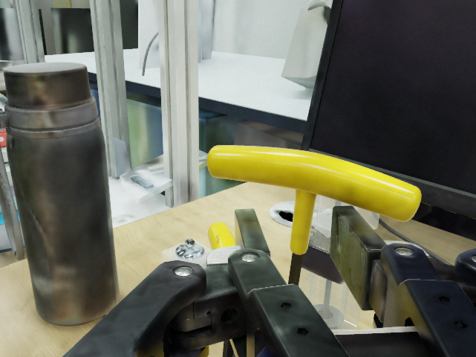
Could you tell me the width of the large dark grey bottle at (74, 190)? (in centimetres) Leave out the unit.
11
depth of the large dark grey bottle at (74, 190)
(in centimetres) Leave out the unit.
38
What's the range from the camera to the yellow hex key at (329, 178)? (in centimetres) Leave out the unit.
17
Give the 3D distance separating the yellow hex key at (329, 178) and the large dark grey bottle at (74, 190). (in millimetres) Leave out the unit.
264
